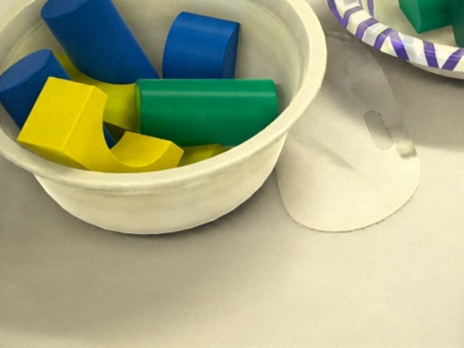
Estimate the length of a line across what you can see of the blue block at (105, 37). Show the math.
Actual size ≈ 3.0 cm
Endpoints: (69, 60), (126, 24)
Size in pixels = √((126 - 69)² + (60 - 24)²) = 67 px
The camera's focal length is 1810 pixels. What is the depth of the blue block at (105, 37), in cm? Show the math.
Distance = focal length × actual size / size in pixels = 1810 × 3.0 / 67 = 81.0 cm
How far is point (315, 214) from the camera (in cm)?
77.9
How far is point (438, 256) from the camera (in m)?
0.757
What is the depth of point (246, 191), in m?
0.767
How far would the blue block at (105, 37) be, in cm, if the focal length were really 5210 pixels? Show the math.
Distance = focal length × actual size / size in pixels = 5210 × 3.0 / 67 = 233.3 cm
